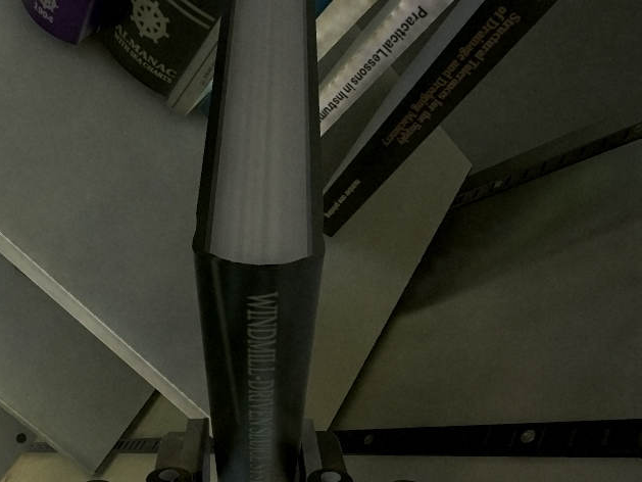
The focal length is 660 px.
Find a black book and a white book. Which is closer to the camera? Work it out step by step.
Black book: pixel (268, 87), depth: about 15.5 cm
White book: pixel (348, 76), depth: about 31.2 cm
Depths: 15.5 < 31.2
Closer: black book
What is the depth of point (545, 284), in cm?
36.0
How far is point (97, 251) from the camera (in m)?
0.345
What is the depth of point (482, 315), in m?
0.383
